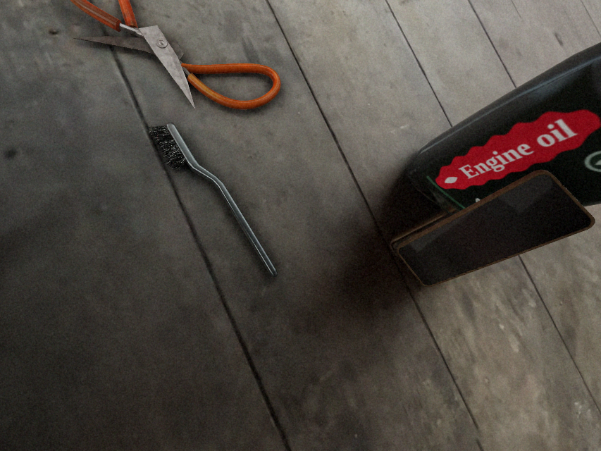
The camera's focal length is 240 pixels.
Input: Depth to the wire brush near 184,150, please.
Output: 22.5 centimeters
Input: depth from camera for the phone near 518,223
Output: 22.3 centimeters
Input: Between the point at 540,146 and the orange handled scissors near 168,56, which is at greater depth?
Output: the orange handled scissors near 168,56
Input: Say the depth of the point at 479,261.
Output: 25.0 centimeters
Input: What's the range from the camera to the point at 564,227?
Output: 21.1 centimeters
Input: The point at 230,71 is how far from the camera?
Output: 25.9 centimeters
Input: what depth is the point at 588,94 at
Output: 16.4 centimeters
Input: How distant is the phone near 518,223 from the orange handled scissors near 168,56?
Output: 36.8 centimeters
